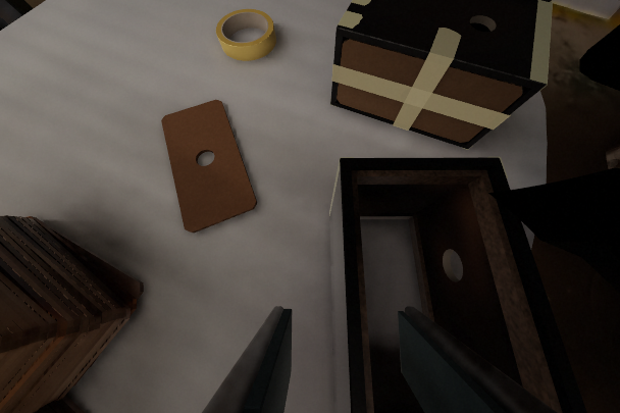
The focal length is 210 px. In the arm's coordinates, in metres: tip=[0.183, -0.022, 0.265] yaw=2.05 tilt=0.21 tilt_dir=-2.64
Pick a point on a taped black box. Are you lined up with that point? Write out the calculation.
Taped black box: pixel (463, 46)
Where the gripper would land: (326, 293)
Offset right in the picture ≈ 0.139 m
Offset up in the picture ≈ 0.240 m
Picture right, in the arm's axes = (cos(yaw), sin(yaw)) = (cos(2.05), sin(2.05)) = (-0.461, 0.887)
Picture up, in the arm's axes = (-sin(yaw), cos(yaw)) = (-0.887, -0.461)
Move = offset right * picture right + offset up * picture up = 0.139 * (-0.461, 0.887) + 0.240 * (-0.887, -0.461) = (-0.277, 0.013) m
Target = tip + move = (0.183, -0.022) + (-0.277, 0.013) = (-0.094, -0.009) m
Distance to move = sqrt((-0.277)^2 + 0.013^2) = 0.277 m
Lined up (within 0.02 m)? 0.277 >= 0.02, so no
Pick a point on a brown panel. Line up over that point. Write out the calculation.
Brown panel: pixel (214, 203)
Where the gripper would land: (326, 293)
Offset right in the picture ≈ -0.141 m
Offset up in the picture ≈ 0.105 m
Picture right, in the arm's axes = (cos(yaw), sin(yaw)) = (cos(2.05), sin(2.05)) = (-0.461, 0.887)
Picture up, in the arm's axes = (-sin(yaw), cos(yaw)) = (-0.887, -0.461)
Move = offset right * picture right + offset up * picture up = -0.141 * (-0.461, 0.887) + 0.105 * (-0.887, -0.461) = (-0.028, -0.173) m
Target = tip + move = (0.183, -0.022) + (-0.028, -0.173) = (0.155, -0.195) m
Distance to move = sqrt((-0.028)^2 + (-0.173)^2) = 0.175 m
Lined up to begin with (within 0.02 m)? 0.175 >= 0.02, so no
